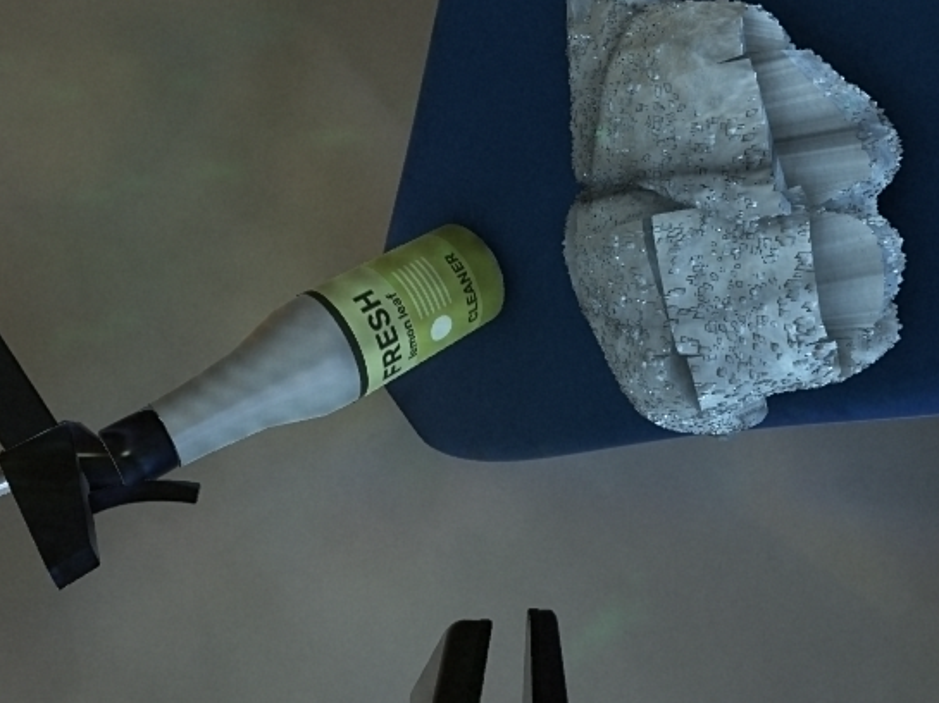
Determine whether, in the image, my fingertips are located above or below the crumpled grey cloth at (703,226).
Below.
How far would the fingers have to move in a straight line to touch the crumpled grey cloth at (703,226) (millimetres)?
144
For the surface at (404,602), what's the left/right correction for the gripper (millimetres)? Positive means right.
-41
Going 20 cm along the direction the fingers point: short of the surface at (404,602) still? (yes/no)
Yes.
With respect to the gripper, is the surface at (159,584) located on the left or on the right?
left
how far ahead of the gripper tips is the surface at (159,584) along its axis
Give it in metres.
0.268
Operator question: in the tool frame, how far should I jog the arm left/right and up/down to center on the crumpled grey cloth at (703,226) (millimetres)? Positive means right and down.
[72, -29]
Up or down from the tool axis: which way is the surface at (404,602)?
down
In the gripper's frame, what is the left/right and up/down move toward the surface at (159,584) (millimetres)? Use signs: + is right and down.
[-202, 279]
